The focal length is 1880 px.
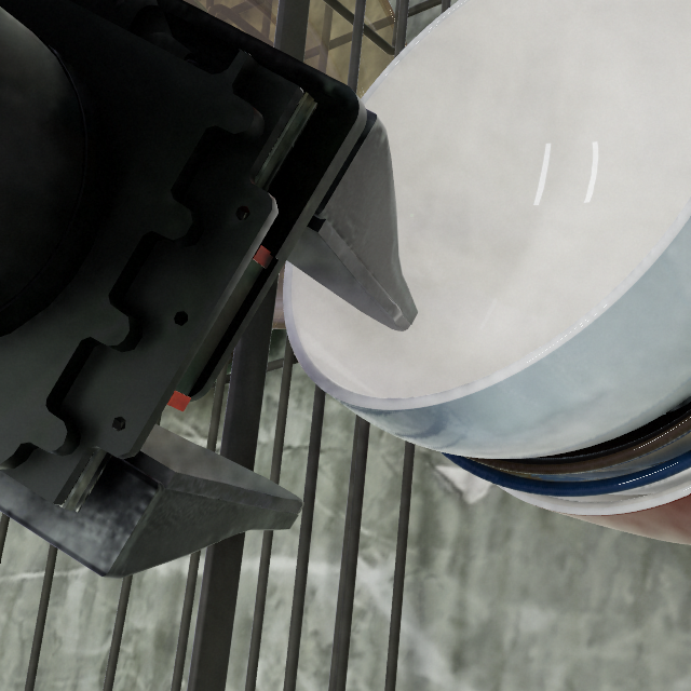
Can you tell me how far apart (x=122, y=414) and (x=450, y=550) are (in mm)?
225

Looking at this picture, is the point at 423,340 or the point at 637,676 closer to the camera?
the point at 423,340

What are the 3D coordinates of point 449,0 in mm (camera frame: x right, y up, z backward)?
(32, 107, -584)

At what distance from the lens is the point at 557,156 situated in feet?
1.455

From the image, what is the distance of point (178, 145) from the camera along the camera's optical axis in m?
0.308

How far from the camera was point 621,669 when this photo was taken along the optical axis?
0.467m

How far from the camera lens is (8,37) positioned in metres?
0.281

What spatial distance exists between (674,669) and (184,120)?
8.53 inches

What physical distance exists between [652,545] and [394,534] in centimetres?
8.6

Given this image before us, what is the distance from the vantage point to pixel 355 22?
20.25 inches

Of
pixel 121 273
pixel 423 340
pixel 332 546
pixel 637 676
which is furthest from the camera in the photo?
pixel 332 546

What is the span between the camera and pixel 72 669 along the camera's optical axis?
1.955 feet

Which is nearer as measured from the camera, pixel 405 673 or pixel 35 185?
pixel 35 185

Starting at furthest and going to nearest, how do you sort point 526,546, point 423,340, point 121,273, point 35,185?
1. point 526,546
2. point 423,340
3. point 121,273
4. point 35,185

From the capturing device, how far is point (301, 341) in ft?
1.325

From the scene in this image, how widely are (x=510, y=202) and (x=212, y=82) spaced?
151 millimetres

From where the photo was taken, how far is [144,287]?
31.1 centimetres

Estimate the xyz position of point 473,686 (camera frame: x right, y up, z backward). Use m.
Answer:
(0.034, -0.089, -0.494)

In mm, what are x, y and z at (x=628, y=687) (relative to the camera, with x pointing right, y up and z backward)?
(70, -84, -464)

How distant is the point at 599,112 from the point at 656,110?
1.5 centimetres

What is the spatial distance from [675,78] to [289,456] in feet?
0.662

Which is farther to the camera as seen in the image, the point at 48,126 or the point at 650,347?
the point at 650,347

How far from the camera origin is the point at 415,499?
21.07 inches
